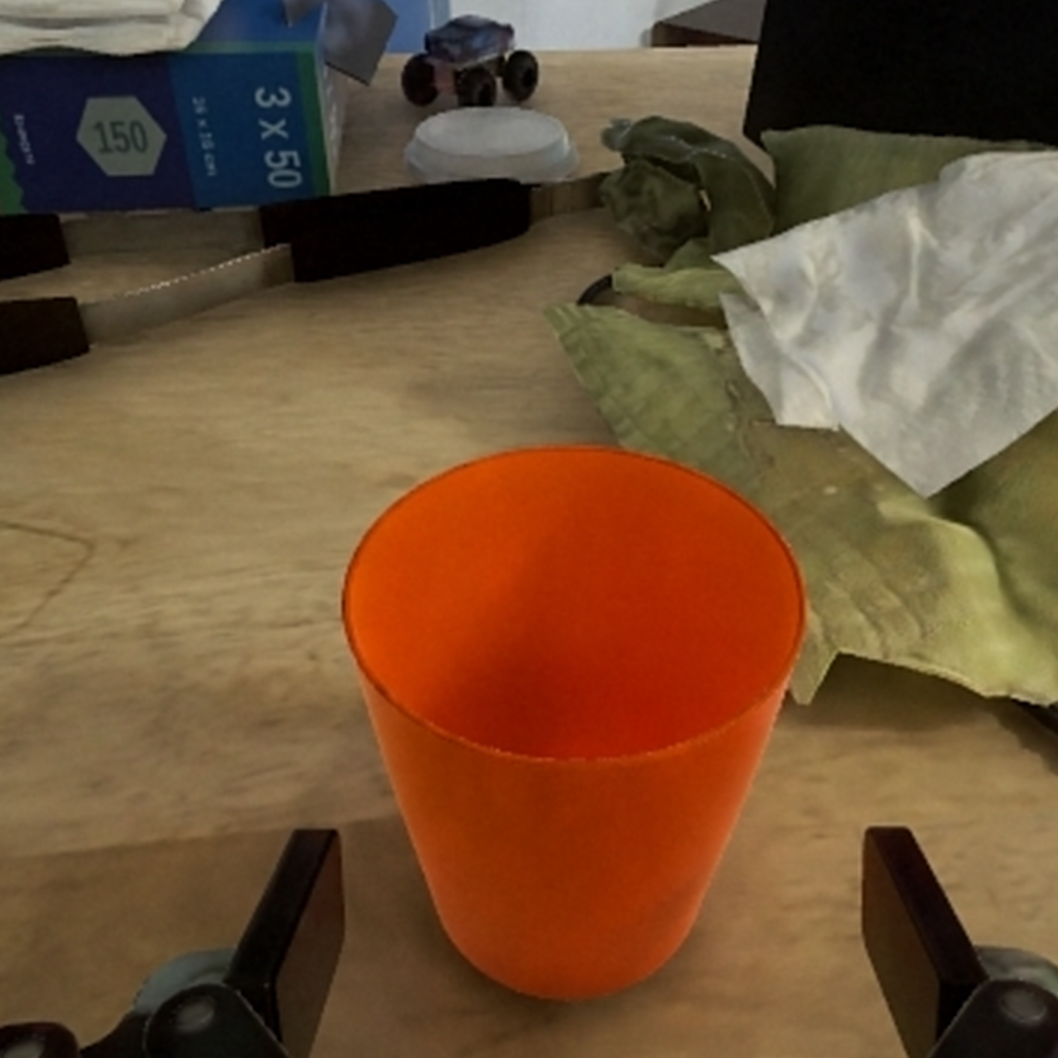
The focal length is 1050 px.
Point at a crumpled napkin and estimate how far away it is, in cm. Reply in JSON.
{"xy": [857, 307], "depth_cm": 29.3}
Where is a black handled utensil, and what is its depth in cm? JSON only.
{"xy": [411, 227], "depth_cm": 44.6}
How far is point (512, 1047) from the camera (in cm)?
19.5
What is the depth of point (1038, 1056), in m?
0.120
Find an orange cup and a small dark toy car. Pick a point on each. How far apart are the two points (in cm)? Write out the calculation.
Orange cup: pixel (634, 613), depth ≈ 22.1 cm
Small dark toy car: pixel (465, 63), depth ≈ 59.7 cm
Gap in the image plane ≈ 26.8 cm
Depth gap = 59.7 − 22.1 = 37.6 cm
Distance = √(gap in the image plane² + depth gap²) = √(26.8² + 37.6²) = 46.2 cm
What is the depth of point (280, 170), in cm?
49.7
